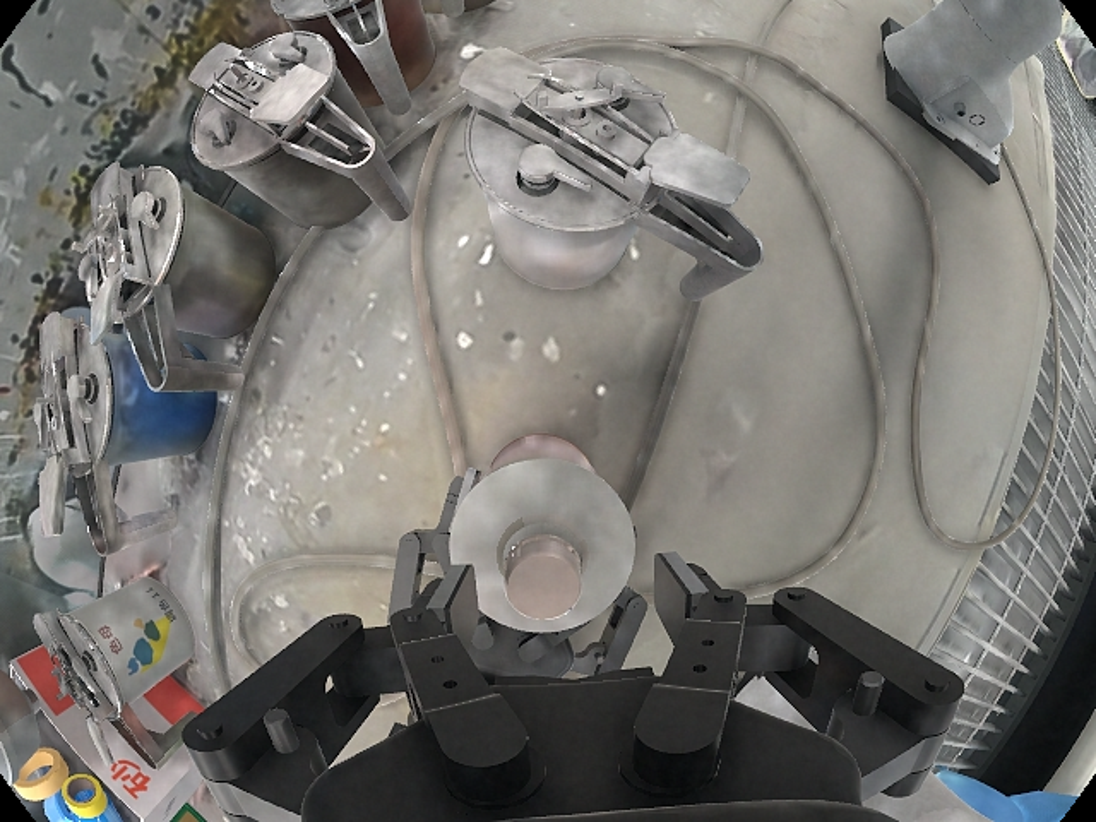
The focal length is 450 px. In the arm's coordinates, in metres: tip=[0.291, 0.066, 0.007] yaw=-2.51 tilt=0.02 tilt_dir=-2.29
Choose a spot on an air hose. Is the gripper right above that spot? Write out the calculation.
Air hose: pixel (798, 158)
Where the gripper would land: (564, 576)
Gap right in the picture ≈ 0.248 m
Gap up in the picture ≈ 0.275 m
Picture right, in the arm's axes = (cos(yaw), sin(yaw)) = (cos(-2.51), sin(-2.51)) = (-0.807, -0.590)
Picture up, in the arm's axes = (-sin(yaw), cos(yaw)) = (0.590, -0.807)
Move = gap right · picture right + gap up · picture up = 0.248 · (-0.807, -0.590) + 0.275 · (0.590, -0.807) = (-0.038, -0.368) m
New position = tip + move = (0.291, 0.066) + (-0.038, -0.368) = (0.253, -0.302) m
Distance to move = √((-0.038)² + (-0.368)²) = 0.370 m
Lined up (within 0.02 m)? 0.370 ≥ 0.02, so no
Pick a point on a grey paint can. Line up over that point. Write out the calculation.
Grey paint can: pixel (550, 196)
Where the gripper would land: (564, 576)
Gap right in the picture ≈ 0.006 m (measured parallel to the ground, though from here the point appears left of the landing spot)
Gap up in the picture ≈ 0.164 m
Picture right, in the arm's axes = (cos(yaw), sin(yaw)) = (cos(-2.51), sin(-2.51)) = (-0.807, -0.590)
Picture up, in the arm's axes = (-sin(yaw), cos(yaw)) = (0.590, -0.807)
Move = gap right · picture right + gap up · picture up = 0.006 · (-0.807, -0.590) + 0.164 · (0.590, -0.807) = (0.092, -0.136) m
New position = tip + move = (0.291, 0.066) + (0.092, -0.136) = (0.383, -0.070) m
Distance to move = √(0.092² + (-0.136)²) = 0.164 m
Lined up already (within 0.02 m)? 0.164 ≥ 0.02, so no
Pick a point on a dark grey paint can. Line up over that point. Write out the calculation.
Dark grey paint can: pixel (319, 146)
Where the gripper would land: (564, 576)
Gap right in the picture ≈ -0.128 m
Gap up in the picture ≈ 0.224 m
Picture right, in the arm's axes = (cos(yaw), sin(yaw)) = (cos(-2.51), sin(-2.51)) = (-0.807, -0.590)
Picture up, in the arm's axes = (-sin(yaw), cos(yaw)) = (0.590, -0.807)
Move = gap right · picture right + gap up · picture up = -0.128 · (-0.807, -0.590) + 0.224 · (0.590, -0.807) = (0.235, -0.105) m
New position = tip + move = (0.291, 0.066) + (0.235, -0.105) = (0.526, -0.039) m
Distance to move = √(0.235² + (-0.105)²) = 0.257 m
Lined up already (within 0.02 m)? 0.257 ≥ 0.02, so no
